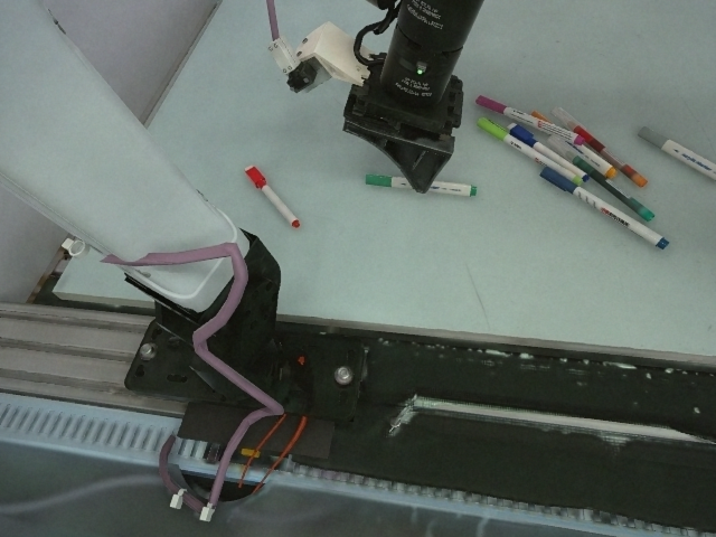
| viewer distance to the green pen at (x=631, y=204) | 47.6 centimetres. |
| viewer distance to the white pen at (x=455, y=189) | 51.1 centimetres. |
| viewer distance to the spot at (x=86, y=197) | 19.1 centimetres. |
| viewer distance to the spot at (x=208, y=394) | 39.0 centimetres. |
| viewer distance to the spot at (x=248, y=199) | 54.6 centimetres. |
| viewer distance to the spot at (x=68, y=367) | 44.5 centimetres. |
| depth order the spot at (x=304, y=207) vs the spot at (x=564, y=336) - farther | The spot at (x=304, y=207). |
